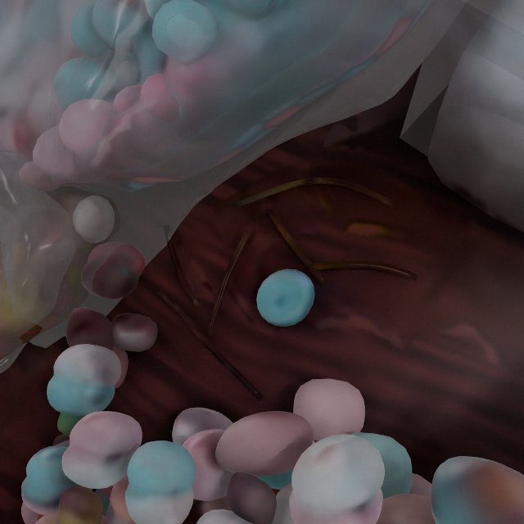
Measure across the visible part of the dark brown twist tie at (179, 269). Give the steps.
Real size: about 3.8 cm
Endpoints: (168, 241), (196, 309)
Size in pixels = sqrt((196 - 168)^2 + (309 - 241)^2) = 74 px
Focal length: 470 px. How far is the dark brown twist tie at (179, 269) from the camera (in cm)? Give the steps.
Depth = focal length * real size / size in pixels = 470 * 3.8 / 74 = 24.1 cm
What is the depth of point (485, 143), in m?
0.189
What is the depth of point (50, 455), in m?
0.182
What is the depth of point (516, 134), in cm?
17.5
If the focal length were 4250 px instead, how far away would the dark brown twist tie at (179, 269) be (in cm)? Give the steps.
Depth = focal length * real size / size in pixels = 4250 * 3.8 / 74 = 218.2 cm
